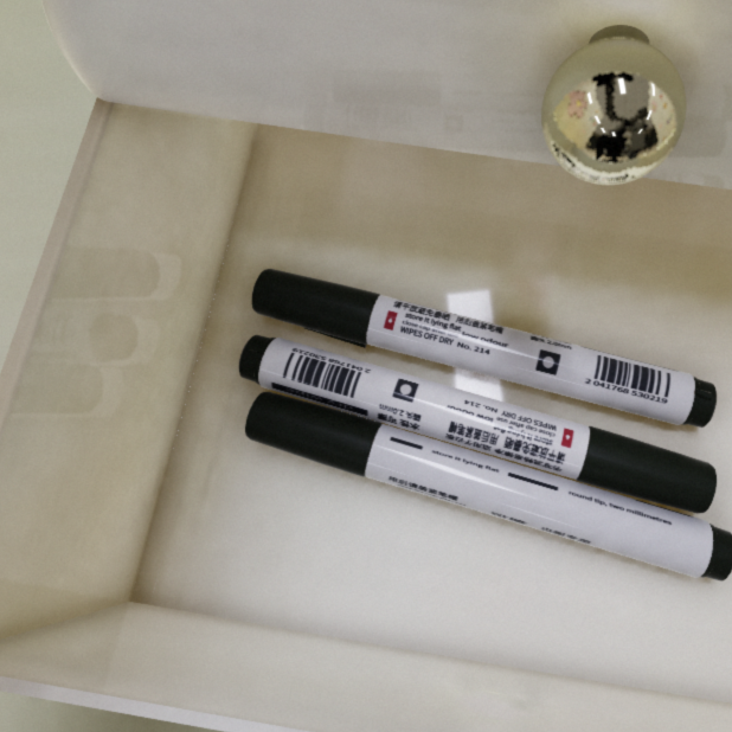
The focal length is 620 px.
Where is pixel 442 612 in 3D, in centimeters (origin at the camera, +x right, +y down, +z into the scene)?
(2.3, 6.9, 18.1)

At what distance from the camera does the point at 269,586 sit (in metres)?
0.189

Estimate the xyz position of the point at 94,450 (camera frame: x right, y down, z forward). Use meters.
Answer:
(-0.063, 0.019, 0.163)

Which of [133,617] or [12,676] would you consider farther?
[133,617]

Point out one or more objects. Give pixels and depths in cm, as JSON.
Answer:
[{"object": "black capped marker", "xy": [519, 425], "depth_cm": 17.1}]

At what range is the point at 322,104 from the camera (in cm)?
12.3

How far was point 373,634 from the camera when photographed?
0.182 meters

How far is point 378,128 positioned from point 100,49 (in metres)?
0.054

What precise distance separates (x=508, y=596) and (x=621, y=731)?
50 millimetres

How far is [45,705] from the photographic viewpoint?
27.7cm

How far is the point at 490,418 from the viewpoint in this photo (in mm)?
173

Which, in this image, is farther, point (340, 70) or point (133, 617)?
point (133, 617)

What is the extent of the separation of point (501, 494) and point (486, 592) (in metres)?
0.031

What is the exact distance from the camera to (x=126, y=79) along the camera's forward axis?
0.432ft

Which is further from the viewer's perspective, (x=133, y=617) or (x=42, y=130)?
(x=42, y=130)

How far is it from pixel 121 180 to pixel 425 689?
13.5cm

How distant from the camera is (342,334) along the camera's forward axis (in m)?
0.188

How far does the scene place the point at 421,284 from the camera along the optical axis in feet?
0.652
